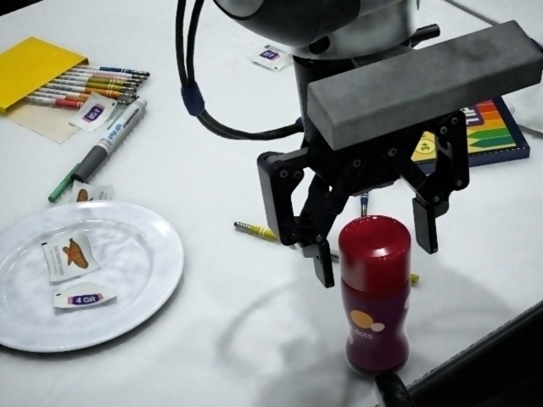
**Question:** How far does the pepper packet at 60,259 lie from the point of view of this shot, in millimetres?
**Answer:** 920 mm

**Question:** Give me the direct distance from point 224,222 to the pepper packet at 60,259. Measure in millimetres.
**Answer:** 148 mm

**Question:** the camera and the white plate at 143,260 more than 600 mm apart?
**Answer:** yes

**Question:** Check if the printed packet at 103,108 is closer to camera than point 300,374.
**Answer:** no

**Question:** Let me check the distance from point 84,55 to the printed packet at 103,108. Measure in millimetres.
**Answer:** 129 mm

**Question:** Where along the depth axis is point 188,74, counting from the camera, in millimetres?
**Answer:** 639 mm

**Question:** So how far away from us is point 534,122 in this picture, in millimetres?
**Answer:** 1006 mm

**Question:** Please tell me the depth of point 153,157 as seen from the camera. Measure in millimetres.
**Answer:** 1033 mm

